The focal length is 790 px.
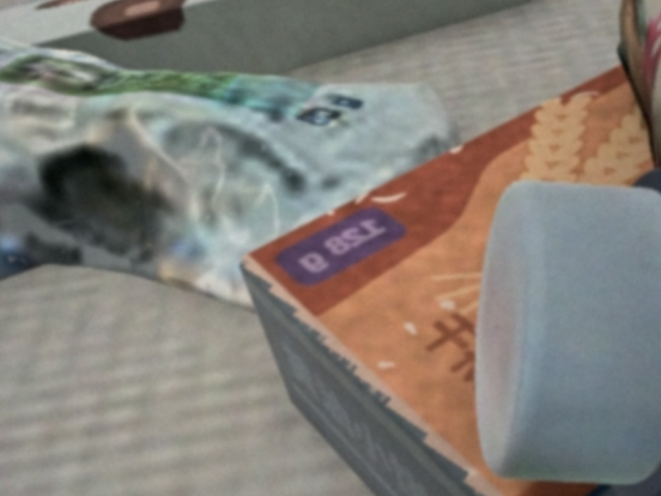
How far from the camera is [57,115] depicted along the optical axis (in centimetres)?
26.1

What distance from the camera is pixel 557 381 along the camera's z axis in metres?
0.072

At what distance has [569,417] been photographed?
0.073 m

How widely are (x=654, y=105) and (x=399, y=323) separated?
0.219 feet

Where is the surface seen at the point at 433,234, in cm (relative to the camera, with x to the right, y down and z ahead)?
(2.2, -0.3, 16.3)

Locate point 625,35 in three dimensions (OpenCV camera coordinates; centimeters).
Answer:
(6.8, -4.8, 17.6)

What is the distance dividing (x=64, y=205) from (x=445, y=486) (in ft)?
0.594

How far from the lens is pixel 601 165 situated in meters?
0.170

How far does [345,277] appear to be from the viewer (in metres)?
0.158

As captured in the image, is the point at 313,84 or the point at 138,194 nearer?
the point at 138,194

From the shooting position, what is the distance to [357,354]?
0.458 ft

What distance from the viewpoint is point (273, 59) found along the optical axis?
34.9cm

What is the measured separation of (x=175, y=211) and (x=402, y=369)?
0.426 feet

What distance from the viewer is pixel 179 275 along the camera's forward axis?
24.2 centimetres

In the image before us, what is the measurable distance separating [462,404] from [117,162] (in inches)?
6.43
